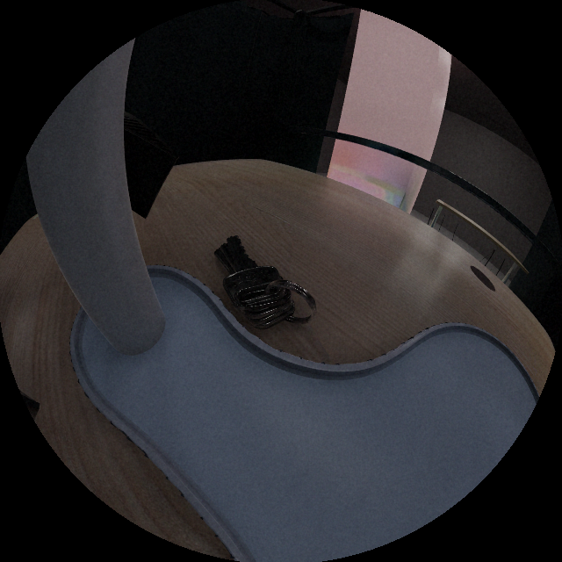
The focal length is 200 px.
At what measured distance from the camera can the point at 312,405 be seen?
4.0cm

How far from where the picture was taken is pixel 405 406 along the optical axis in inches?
1.57

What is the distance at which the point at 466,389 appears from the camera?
0.136 ft

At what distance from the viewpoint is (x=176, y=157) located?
0.050 meters

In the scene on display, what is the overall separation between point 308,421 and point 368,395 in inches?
0.72

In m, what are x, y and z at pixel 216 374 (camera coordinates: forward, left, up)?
(0.043, 0.016, -0.023)

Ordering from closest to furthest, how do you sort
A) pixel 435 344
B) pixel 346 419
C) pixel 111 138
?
pixel 111 138, pixel 346 419, pixel 435 344

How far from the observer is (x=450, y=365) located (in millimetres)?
50

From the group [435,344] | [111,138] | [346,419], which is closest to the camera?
[111,138]

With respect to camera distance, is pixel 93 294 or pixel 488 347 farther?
pixel 488 347

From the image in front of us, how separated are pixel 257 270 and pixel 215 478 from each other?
0.072 metres

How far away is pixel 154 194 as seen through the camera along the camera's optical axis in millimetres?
56

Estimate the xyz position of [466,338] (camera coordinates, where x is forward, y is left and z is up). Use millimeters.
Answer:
(61, -90, -28)

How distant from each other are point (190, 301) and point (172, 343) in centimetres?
1.6

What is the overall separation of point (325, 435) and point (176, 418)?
0.034 metres

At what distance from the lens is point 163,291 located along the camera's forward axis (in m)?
0.060

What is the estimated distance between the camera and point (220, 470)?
0.084ft

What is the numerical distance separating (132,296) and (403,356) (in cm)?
7.9

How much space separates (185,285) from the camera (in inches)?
2.49

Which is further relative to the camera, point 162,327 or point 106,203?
point 162,327

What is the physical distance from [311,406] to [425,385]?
0.131 ft

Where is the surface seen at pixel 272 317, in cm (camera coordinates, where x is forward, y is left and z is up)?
(6.9, 0.3, -1.3)
